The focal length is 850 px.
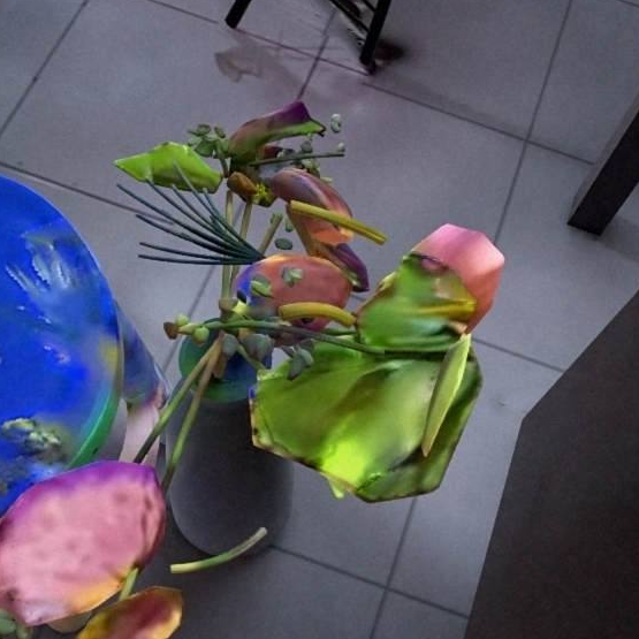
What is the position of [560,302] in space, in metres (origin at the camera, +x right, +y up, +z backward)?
(0.289, 0.021, -1.014)

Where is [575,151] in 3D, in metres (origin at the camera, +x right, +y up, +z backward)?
(0.335, 0.220, -1.115)

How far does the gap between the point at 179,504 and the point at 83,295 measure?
240mm

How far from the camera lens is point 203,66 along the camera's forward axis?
112.3 centimetres

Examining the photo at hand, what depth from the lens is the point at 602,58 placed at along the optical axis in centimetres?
119.1

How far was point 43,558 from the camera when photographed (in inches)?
15.55

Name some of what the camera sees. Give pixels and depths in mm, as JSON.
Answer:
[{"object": "flowers", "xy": [317, 405], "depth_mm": 406}]

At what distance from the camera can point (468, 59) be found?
3.832 ft

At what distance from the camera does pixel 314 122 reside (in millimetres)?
576

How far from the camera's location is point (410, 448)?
1.282ft

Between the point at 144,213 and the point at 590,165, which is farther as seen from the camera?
the point at 590,165

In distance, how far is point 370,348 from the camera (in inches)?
15.79

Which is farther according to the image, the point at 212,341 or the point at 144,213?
the point at 144,213

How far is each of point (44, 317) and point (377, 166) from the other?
587 millimetres

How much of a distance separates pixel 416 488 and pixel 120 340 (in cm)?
28.4

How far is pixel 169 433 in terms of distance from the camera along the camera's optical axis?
0.635 m

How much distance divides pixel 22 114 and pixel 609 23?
0.809 meters

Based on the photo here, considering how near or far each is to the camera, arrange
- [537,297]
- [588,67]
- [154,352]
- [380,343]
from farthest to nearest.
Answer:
[588,67]
[537,297]
[154,352]
[380,343]
